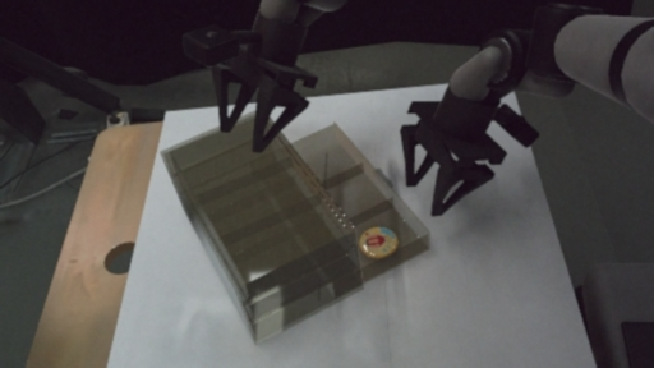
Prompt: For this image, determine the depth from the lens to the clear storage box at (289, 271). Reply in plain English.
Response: The clear storage box at (289, 271) sits about 68.2 centimetres away.

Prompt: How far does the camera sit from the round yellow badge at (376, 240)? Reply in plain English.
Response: Estimated at 79.4 centimetres.

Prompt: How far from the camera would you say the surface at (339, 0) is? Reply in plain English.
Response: Depth: 72.2 centimetres.

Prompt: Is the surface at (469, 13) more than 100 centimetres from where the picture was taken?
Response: yes

